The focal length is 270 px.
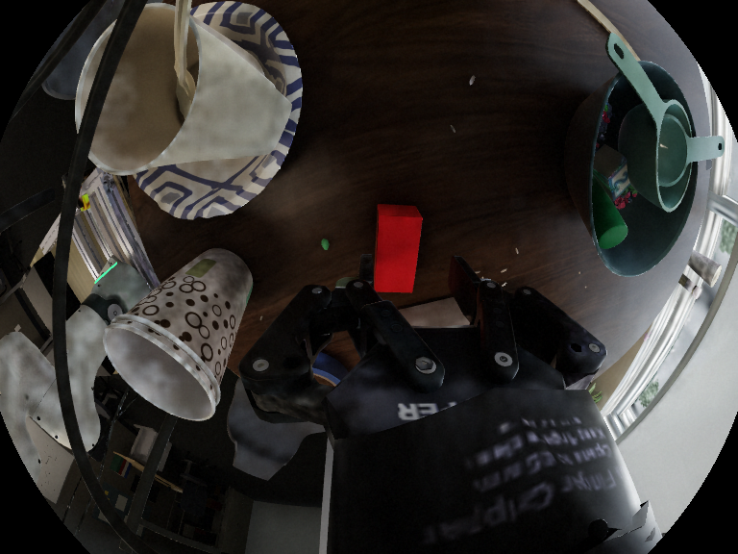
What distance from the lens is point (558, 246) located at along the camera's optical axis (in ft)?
0.699

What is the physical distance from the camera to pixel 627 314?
0.268 m

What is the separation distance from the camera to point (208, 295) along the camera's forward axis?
0.157m

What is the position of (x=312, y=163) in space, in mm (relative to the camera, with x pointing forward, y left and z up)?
(178, 40, 80)

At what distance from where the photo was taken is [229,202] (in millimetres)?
156

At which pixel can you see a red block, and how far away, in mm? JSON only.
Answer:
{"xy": [401, 240], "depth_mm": 180}

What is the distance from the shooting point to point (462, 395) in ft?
0.227

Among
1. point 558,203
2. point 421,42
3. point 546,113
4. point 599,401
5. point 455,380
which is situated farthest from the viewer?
point 599,401

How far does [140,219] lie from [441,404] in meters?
0.284

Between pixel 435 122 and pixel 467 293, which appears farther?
pixel 435 122

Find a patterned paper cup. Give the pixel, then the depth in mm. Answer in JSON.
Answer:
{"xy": [155, 361], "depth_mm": 156}

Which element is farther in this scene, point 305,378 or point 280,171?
point 280,171

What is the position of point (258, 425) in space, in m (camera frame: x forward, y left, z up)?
(1.419, 0.694, -0.929)

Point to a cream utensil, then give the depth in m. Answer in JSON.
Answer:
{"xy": [188, 86], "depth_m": 0.096}

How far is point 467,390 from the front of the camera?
0.071 meters

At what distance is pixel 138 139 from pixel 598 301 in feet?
1.502

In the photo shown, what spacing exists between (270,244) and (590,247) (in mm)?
309

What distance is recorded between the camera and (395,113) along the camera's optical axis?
0.160m

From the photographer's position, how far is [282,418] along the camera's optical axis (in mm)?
82

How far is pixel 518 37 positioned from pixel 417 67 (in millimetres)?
88

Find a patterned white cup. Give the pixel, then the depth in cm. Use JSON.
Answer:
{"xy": [191, 319], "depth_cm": 13.3}

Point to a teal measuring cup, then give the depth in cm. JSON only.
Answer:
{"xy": [633, 126], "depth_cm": 10.8}
